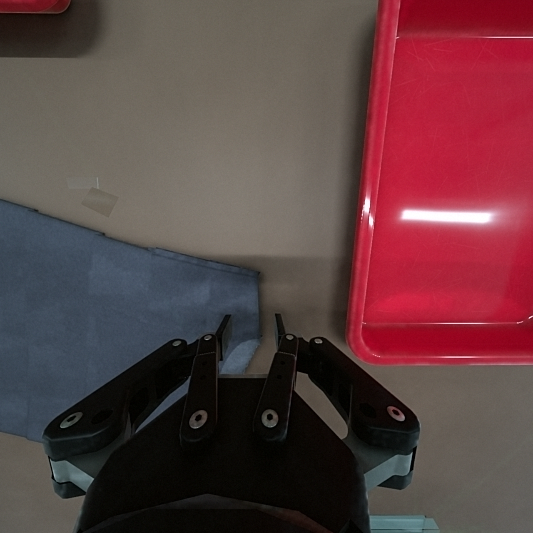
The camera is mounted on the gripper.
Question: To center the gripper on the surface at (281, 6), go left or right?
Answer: right

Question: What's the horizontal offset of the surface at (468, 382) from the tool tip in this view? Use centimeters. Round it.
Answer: 28 centimeters to the right

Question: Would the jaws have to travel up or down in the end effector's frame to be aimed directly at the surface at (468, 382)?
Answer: down

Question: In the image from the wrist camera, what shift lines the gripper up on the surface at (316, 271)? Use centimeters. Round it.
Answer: 7 centimeters to the right, then 5 centimeters up

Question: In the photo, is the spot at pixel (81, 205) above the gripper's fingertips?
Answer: yes

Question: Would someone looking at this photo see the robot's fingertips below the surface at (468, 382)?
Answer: no

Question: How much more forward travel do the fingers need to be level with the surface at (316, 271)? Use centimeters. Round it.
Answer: 3 centimeters

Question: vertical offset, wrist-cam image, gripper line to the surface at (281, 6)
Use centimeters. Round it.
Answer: 29 centimeters up

